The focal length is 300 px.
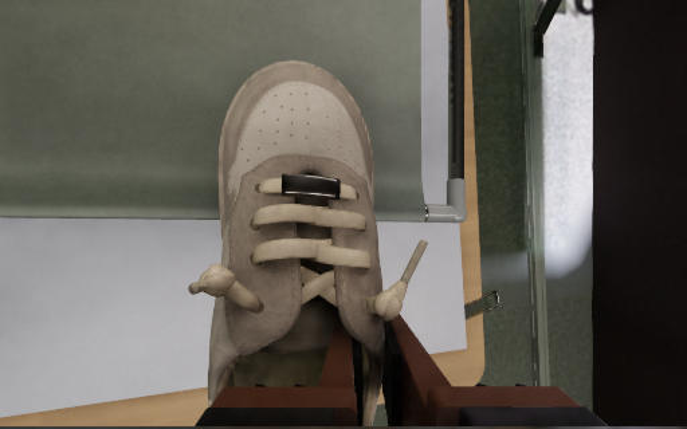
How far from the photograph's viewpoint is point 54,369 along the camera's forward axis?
0.325 metres

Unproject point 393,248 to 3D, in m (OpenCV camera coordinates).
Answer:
(0.067, 0.046, 0.401)

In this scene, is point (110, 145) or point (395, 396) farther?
point (110, 145)

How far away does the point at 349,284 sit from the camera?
91mm

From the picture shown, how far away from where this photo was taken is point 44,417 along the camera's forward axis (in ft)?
1.114

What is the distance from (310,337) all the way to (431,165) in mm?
355

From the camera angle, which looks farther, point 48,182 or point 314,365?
point 48,182

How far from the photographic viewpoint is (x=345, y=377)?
0.236ft

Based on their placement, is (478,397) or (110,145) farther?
(110,145)

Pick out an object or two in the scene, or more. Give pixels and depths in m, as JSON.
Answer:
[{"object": "cream sneaker", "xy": [265, 315], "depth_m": 0.085}]

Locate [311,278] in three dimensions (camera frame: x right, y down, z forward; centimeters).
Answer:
(-1.0, 2.0, 9.2)

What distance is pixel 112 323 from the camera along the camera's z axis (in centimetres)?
33.6

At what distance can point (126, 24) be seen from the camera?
17.5cm

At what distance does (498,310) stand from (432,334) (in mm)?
825

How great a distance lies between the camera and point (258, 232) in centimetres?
9.4

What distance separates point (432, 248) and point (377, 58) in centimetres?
27.7

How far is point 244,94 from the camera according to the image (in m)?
0.116

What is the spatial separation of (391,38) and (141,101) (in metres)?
0.164
